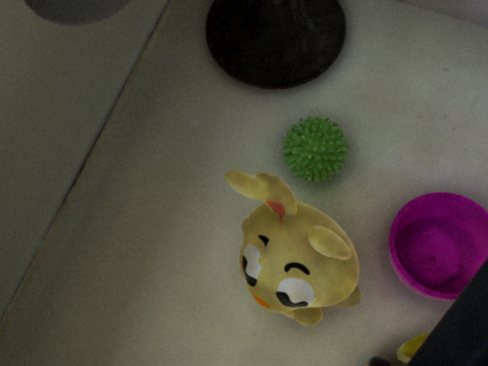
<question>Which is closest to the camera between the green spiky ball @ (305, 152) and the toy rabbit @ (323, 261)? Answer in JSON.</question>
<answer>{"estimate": "toy rabbit"}</answer>
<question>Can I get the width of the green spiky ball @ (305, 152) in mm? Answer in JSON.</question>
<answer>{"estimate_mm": 39}</answer>
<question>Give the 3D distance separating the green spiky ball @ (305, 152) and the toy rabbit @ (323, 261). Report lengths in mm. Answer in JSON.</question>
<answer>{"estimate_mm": 104}</answer>
